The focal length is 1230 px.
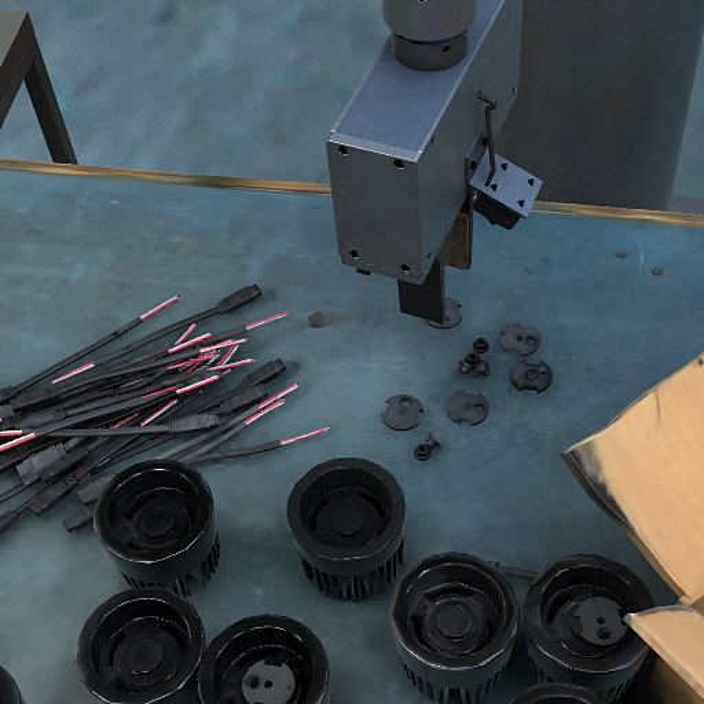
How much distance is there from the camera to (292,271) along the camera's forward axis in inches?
30.45

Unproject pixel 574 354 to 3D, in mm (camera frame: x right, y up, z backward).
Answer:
(130, -1, -719)

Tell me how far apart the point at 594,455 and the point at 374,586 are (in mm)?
163

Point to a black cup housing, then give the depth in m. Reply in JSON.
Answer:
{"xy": [450, 638], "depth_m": 0.576}

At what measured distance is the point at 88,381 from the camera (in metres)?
0.713

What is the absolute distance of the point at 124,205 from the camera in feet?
2.691

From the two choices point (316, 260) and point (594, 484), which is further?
point (316, 260)

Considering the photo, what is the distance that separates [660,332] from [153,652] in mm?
348

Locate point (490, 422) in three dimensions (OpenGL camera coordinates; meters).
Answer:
(0.078, -0.040, -0.693)

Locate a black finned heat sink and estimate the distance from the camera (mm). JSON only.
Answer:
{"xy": [345, 516], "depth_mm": 618}

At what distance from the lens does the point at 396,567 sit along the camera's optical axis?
0.627m

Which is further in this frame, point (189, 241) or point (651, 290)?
point (189, 241)

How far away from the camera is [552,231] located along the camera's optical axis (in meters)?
0.779

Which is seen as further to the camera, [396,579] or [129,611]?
[396,579]

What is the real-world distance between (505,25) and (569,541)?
0.267 meters

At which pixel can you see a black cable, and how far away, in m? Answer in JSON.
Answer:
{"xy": [151, 402], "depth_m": 0.701}

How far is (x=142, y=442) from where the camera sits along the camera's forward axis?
0.694 m

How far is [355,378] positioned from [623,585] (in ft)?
0.696

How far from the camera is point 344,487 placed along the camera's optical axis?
2.074 ft

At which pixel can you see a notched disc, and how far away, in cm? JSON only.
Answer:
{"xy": [585, 612], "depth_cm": 57.4}

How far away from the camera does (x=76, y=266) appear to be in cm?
78.9
